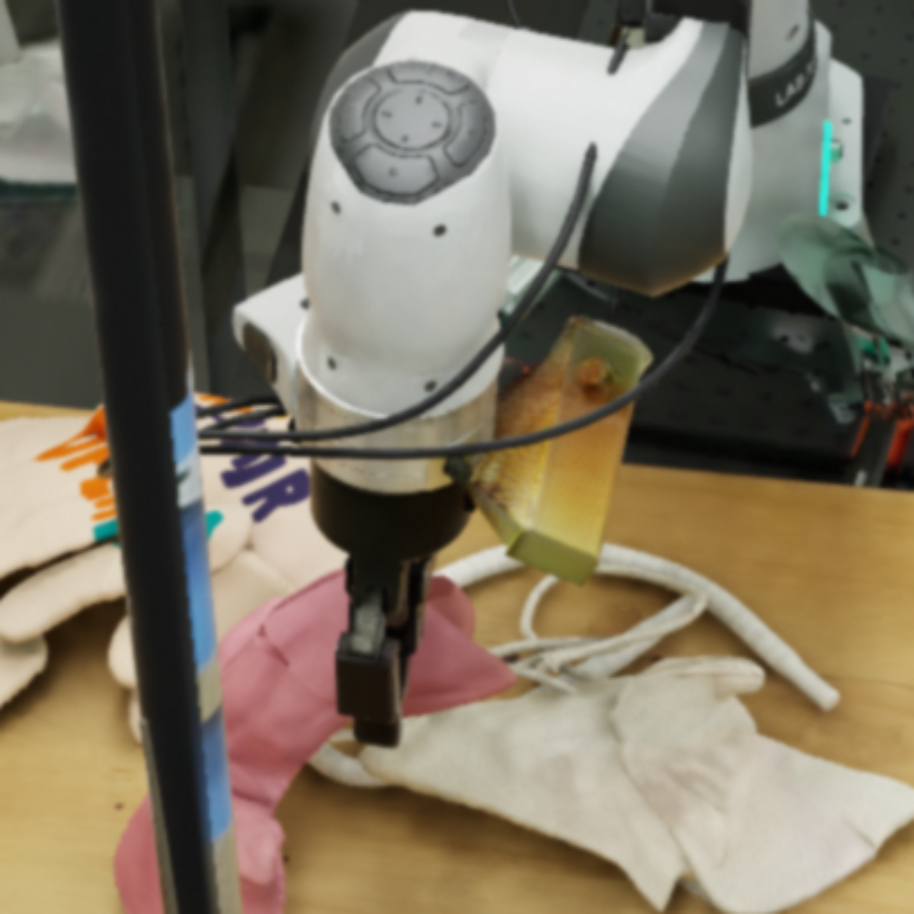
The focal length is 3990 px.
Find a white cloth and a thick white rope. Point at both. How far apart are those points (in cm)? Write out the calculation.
White cloth: at (771, 845), depth ≈ 199.6 cm
Thick white rope: at (728, 615), depth ≈ 210.2 cm
Gap across the image ≈ 11.8 cm
Depth gap = 210.2 - 199.6 = 10.6 cm
Distance = √(gap across the image² + depth gap²) = √(11.8² + 10.6²) = 15.9 cm
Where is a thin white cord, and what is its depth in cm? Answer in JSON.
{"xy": [543, 665], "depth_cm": 203.0}
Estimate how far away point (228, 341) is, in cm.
307.0
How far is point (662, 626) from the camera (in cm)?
204.2
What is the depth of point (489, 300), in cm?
167.2
